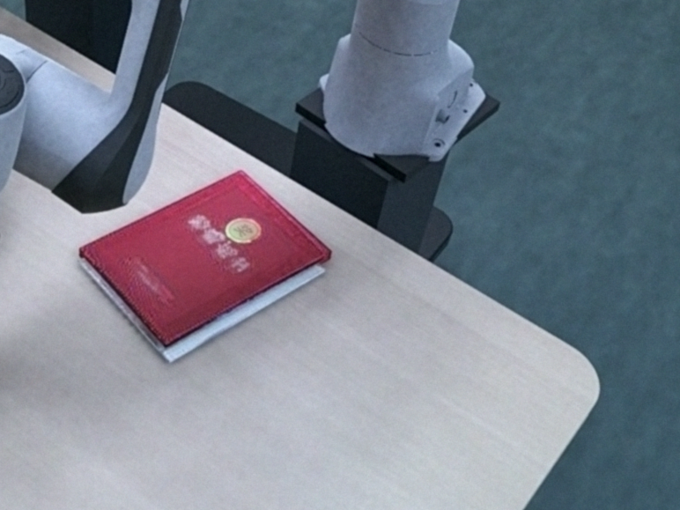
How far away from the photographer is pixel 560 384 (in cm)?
119.1

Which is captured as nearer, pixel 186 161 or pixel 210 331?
pixel 210 331

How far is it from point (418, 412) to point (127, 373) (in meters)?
0.287

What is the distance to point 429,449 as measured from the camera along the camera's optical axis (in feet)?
3.635

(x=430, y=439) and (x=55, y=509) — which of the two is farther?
(x=430, y=439)

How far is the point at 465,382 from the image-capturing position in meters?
1.172

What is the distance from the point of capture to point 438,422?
1132 mm

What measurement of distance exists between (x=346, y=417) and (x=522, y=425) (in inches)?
6.99

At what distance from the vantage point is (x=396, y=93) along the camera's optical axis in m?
1.325

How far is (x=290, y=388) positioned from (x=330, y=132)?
15.06 inches

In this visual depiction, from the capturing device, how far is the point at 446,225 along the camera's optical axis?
2.137m

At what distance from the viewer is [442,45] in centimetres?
130.6

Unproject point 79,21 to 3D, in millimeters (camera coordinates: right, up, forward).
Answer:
(-358, 321, 1599)

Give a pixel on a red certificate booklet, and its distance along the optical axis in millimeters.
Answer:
(172, 262), 1204 millimeters

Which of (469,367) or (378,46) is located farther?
(378,46)

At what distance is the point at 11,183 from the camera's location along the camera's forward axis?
126.1 cm

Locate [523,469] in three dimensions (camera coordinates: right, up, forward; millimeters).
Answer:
(177, -206, 1110)

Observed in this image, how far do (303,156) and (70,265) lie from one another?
36.5 centimetres
